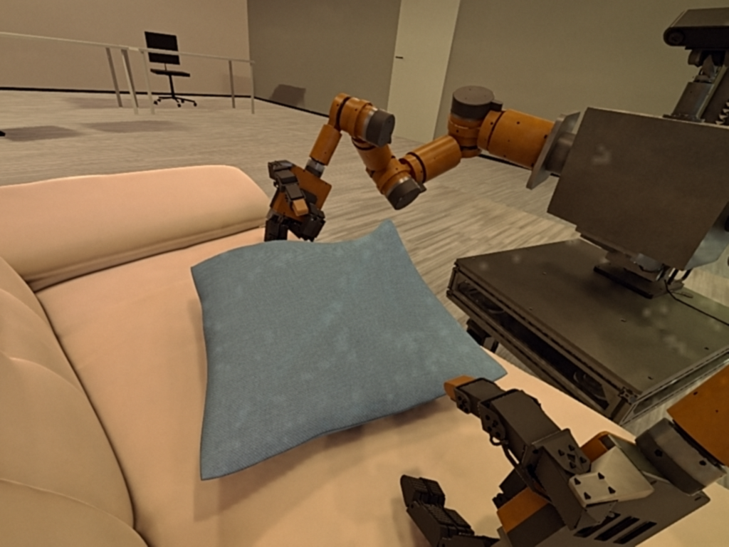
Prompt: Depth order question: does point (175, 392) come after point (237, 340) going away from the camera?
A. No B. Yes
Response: B. Yes

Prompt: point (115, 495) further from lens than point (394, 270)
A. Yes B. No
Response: B. No

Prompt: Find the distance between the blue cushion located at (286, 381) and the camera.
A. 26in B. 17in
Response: B. 17in

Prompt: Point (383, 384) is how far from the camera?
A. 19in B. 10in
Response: A. 19in

